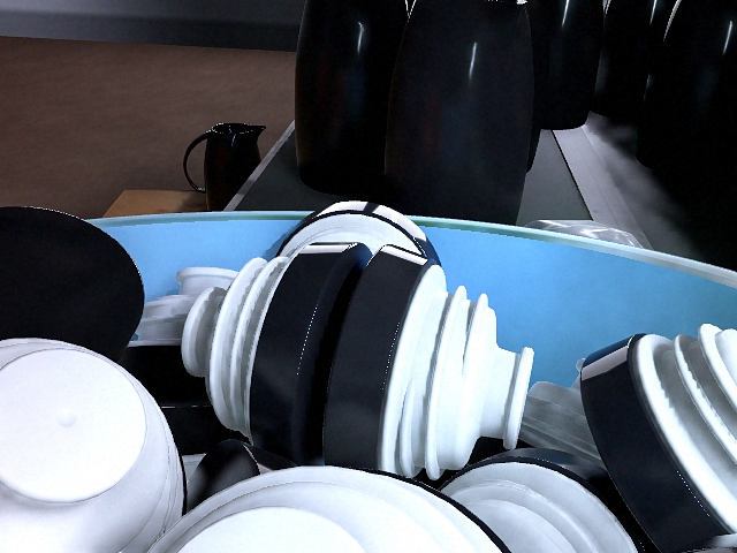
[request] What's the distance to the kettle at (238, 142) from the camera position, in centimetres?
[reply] Somewhere near 138.7 cm.
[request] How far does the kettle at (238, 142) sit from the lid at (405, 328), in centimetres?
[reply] About 124.9 cm apart.
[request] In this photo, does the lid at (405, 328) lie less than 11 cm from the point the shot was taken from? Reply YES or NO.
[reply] NO
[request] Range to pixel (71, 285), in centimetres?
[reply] Somewhere near 24.7 cm.
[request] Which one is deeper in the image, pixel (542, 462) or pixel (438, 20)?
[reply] pixel (438, 20)
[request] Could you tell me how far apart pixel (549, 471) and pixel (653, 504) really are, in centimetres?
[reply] Just about 2.8 cm.
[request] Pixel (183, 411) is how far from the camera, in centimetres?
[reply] Looks like 22.3 cm.
